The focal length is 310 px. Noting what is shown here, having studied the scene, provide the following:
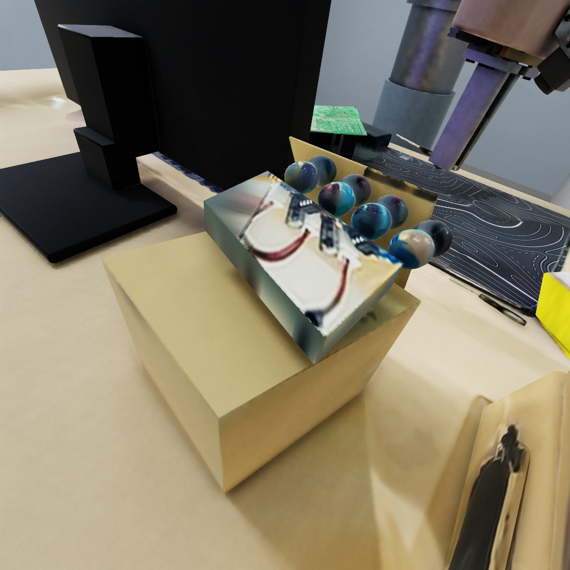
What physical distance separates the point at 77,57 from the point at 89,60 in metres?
0.022

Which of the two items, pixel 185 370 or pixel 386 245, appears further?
pixel 386 245

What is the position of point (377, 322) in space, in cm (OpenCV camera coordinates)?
(4.3, 1.7, 14.6)

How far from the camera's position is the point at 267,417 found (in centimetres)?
13.1

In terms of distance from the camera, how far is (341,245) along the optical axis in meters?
0.132

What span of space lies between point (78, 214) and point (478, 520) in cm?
40.1

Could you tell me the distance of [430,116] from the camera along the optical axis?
76.1cm

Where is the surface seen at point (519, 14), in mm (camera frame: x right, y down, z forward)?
(150, -173, 200)

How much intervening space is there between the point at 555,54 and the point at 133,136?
381 mm

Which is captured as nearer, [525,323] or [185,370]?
[185,370]

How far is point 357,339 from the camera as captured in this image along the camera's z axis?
0.448 ft

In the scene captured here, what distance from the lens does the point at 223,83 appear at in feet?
0.881

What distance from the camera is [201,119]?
31.0cm

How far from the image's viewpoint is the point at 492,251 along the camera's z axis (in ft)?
1.279

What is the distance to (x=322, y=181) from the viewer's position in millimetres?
180

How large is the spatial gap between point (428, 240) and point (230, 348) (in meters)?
0.094

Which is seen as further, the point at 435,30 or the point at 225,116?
the point at 435,30

